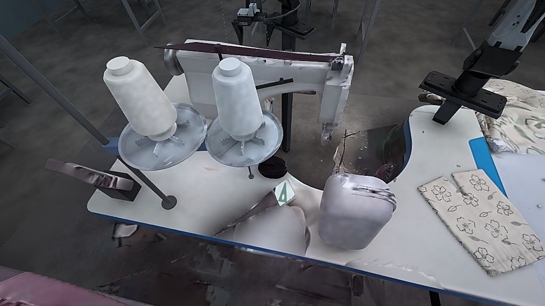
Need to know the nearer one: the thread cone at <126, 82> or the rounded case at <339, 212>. thread cone
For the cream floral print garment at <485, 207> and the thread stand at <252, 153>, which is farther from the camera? cream floral print garment
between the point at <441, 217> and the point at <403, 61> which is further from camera point at <403, 61>
